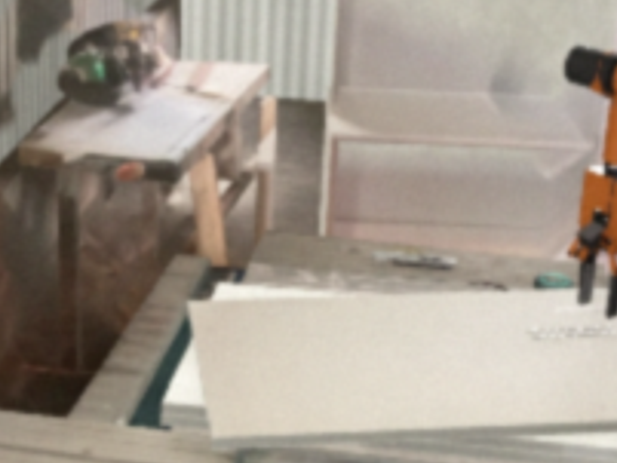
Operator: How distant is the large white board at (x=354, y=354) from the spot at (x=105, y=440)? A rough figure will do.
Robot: ~0.4 m.
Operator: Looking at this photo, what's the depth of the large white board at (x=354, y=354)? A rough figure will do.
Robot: ~1.8 m.
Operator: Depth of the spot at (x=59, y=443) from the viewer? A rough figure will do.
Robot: ~1.7 m.
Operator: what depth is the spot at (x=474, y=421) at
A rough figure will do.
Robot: ~1.7 m.
